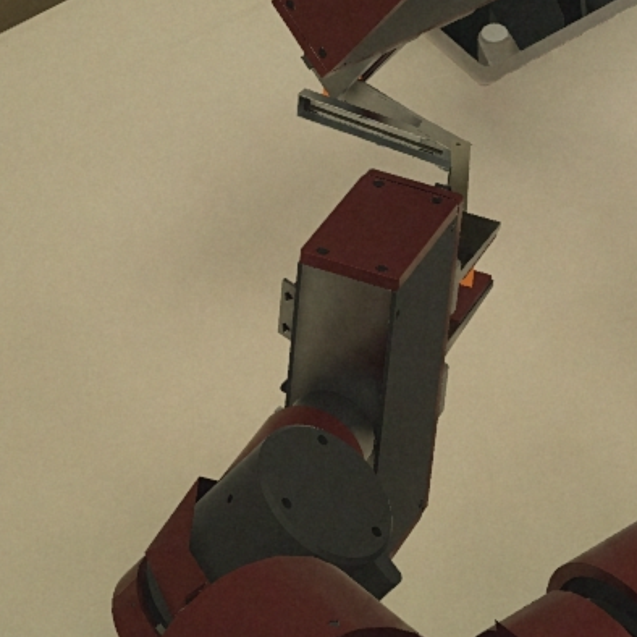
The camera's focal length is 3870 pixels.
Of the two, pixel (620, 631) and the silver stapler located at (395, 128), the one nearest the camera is pixel (620, 631).
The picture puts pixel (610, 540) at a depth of 3.6 ft.
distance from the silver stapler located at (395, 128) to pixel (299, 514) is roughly 1.3 ft
